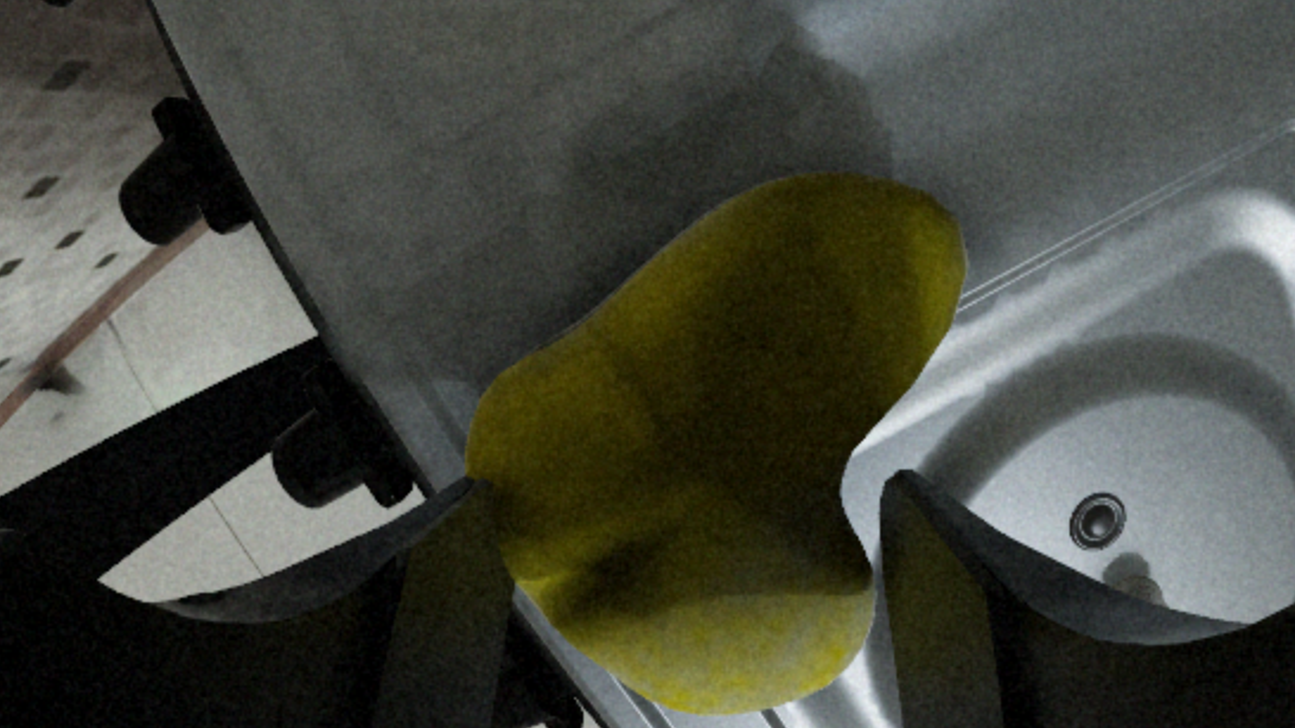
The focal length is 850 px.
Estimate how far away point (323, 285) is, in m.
0.162
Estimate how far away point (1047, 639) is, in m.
0.079
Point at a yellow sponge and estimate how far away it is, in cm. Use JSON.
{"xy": [715, 352], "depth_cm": 13.2}
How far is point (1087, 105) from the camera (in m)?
0.159
